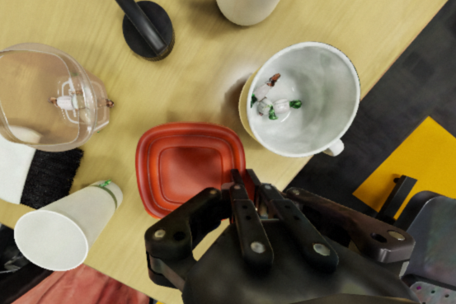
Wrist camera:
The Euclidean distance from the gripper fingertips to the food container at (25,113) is 298 mm.
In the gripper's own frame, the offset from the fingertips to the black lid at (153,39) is 96 mm to the left, 145 mm up and 58 mm forward.
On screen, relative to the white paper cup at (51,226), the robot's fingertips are higher.
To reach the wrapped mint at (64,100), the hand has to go left.
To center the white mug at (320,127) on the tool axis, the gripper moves 114 mm to the right and 43 mm up.
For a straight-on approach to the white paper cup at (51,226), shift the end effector 259 mm to the left and 98 mm down.
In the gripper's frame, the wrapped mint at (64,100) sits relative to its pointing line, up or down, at 78 mm up.
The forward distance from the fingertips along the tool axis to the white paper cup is 38 mm.
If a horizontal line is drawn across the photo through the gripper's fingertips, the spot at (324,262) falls below it.
